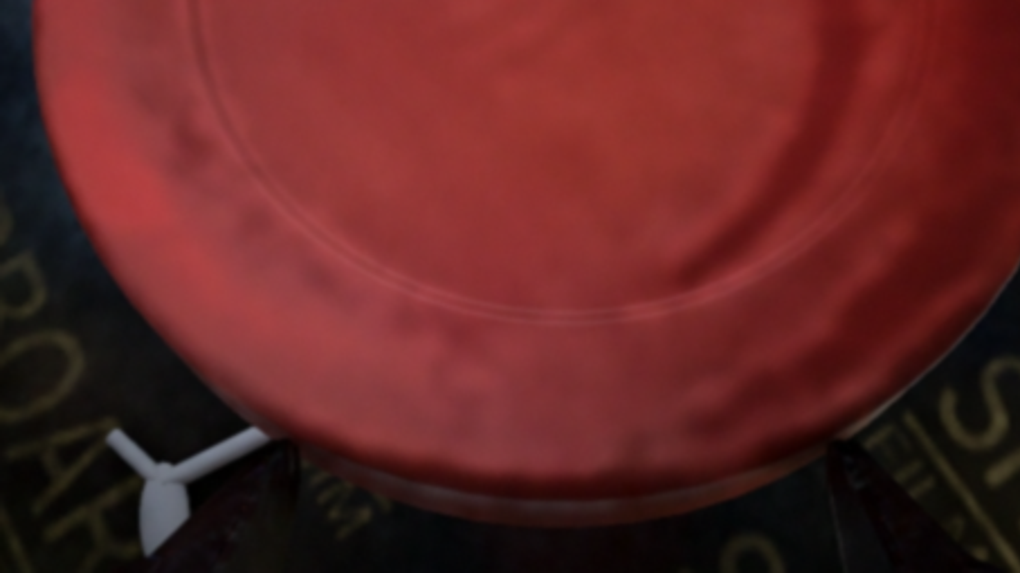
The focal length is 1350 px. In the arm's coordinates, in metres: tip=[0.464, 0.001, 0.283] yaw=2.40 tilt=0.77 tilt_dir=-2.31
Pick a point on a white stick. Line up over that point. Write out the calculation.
White stick: at (167, 508)
Going straight down, the gripper lands: below the image
Error right in the image ~ -0.113 m
Error up in the image ~ 0.023 m
Image right, in the arm's axes = (cos(yaw), sin(yaw)) = (cos(2.40), sin(2.40)) = (-0.737, 0.675)
Image up, in the arm's axes = (-sin(yaw), cos(yaw)) = (-0.675, -0.737)
Move = error right * image right + error up * image up = -0.113 * (-0.737, 0.675) + 0.023 * (-0.675, -0.737) = (0.068, -0.093) m
New position = tip + move = (0.464, 0.001) + (0.068, -0.093) = (0.532, -0.092) m
Length of the move = sqrt(0.068**2 + (-0.093)**2) = 0.115 m
Lined up to begin with (within 0.02 m)? 0.115 >= 0.02, so no
